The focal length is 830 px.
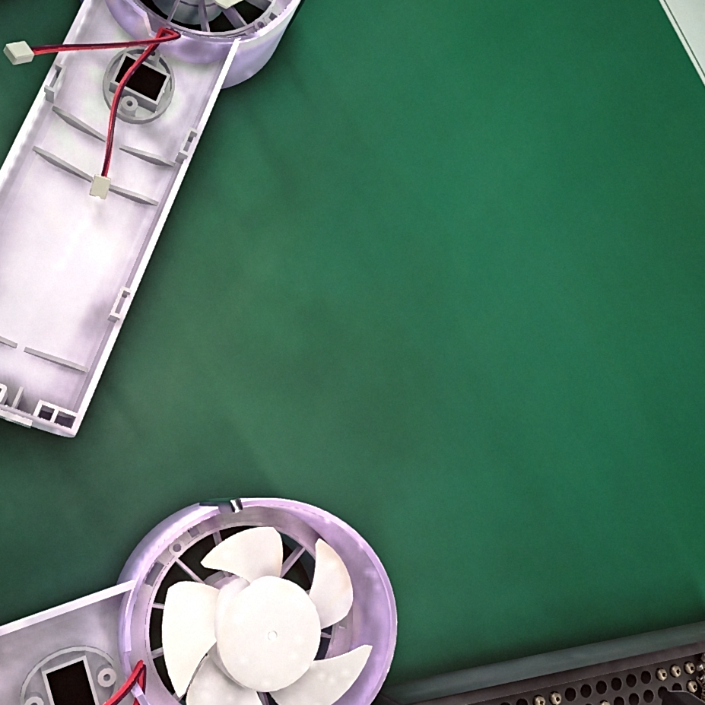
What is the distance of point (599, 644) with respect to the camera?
272 millimetres

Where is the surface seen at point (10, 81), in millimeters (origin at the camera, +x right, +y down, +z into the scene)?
(-98, -77, 237)

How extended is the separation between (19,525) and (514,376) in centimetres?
16.1

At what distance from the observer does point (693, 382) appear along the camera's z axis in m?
0.311

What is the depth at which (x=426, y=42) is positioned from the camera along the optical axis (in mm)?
293

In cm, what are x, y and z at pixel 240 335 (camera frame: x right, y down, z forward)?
(-3.4, -0.5, 24.9)

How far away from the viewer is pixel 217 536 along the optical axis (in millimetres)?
218

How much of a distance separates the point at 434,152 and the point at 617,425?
11.6 centimetres

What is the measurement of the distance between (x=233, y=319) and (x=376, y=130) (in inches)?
3.29

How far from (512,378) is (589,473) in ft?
0.142

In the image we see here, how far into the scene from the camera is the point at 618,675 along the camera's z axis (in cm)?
26.2

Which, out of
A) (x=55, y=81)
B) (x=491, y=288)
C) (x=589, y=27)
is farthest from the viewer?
(x=589, y=27)

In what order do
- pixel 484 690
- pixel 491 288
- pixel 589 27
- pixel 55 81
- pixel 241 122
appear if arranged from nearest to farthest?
1. pixel 55 81
2. pixel 484 690
3. pixel 241 122
4. pixel 491 288
5. pixel 589 27

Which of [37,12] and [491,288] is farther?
[491,288]

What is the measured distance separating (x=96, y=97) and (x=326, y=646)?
6.41 inches

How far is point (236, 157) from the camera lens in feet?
0.850

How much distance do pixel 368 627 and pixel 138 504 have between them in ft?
0.235

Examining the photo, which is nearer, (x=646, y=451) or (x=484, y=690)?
(x=484, y=690)

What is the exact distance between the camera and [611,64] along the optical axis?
32.4 cm

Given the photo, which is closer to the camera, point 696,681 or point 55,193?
point 55,193

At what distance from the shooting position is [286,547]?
243 mm

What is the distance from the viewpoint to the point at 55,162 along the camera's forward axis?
0.219 metres

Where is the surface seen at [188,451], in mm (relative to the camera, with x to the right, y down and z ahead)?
(-47, 28, 238)
